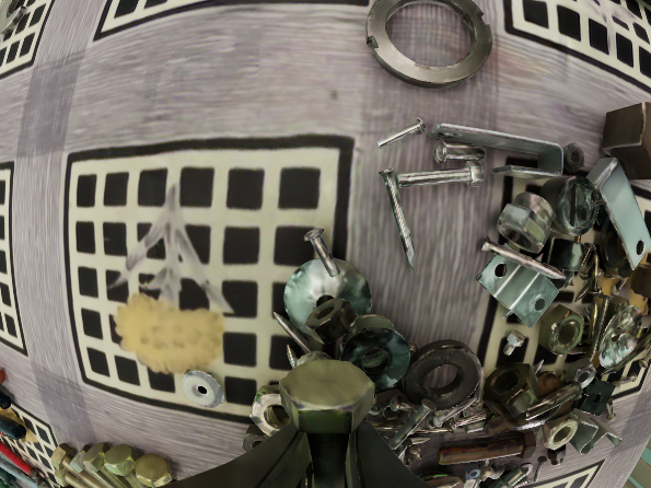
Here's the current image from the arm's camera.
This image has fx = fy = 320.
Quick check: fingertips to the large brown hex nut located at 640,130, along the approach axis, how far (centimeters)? 1.7
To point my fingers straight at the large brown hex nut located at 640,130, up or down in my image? up
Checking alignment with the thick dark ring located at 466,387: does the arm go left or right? right
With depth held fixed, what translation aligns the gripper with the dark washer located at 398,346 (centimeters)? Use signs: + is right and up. 2.3, 1.1
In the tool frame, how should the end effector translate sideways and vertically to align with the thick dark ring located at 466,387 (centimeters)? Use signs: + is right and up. 5.2, -1.1
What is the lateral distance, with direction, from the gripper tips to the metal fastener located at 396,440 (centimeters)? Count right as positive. 2.4
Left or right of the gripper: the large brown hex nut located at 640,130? right
